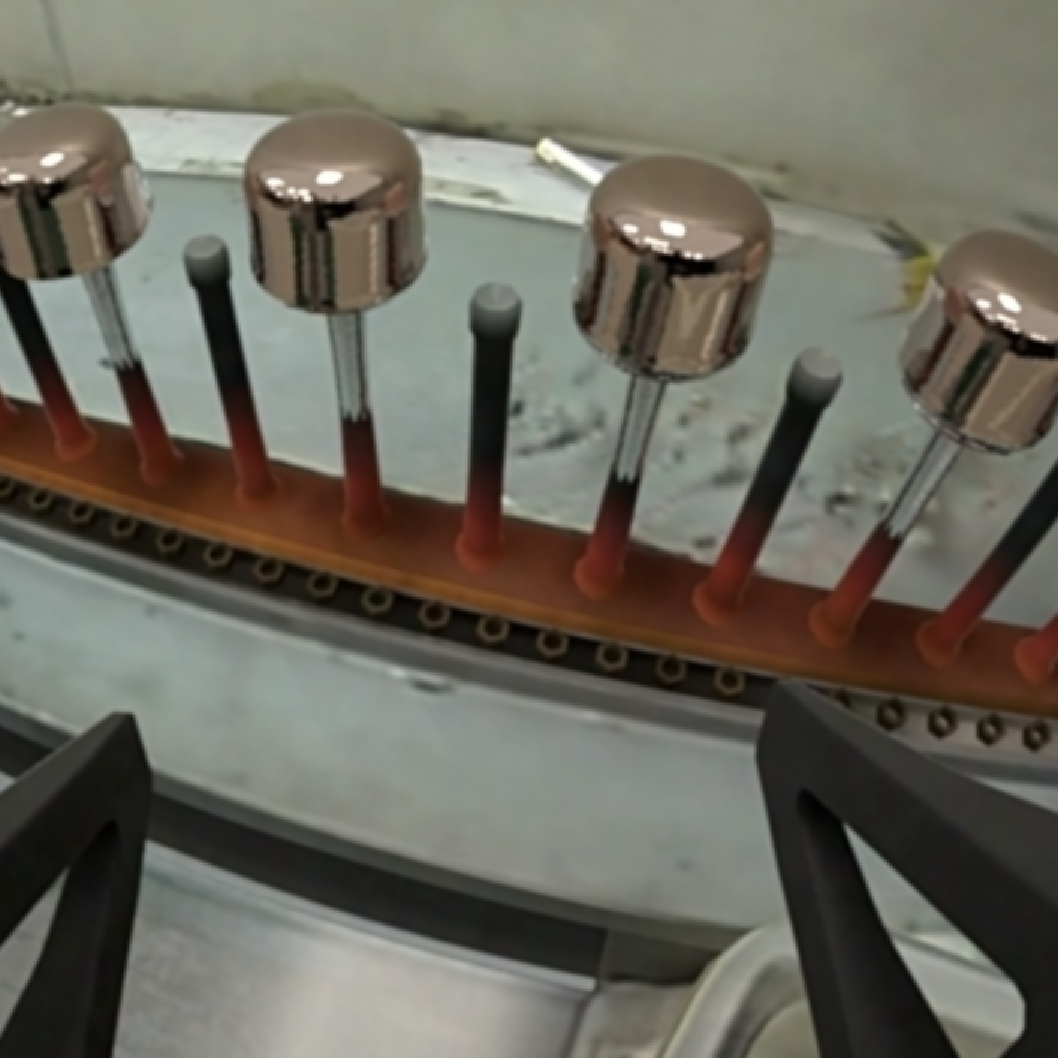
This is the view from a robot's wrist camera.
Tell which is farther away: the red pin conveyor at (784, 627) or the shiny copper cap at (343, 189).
the red pin conveyor
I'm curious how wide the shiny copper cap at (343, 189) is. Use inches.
2.0 in
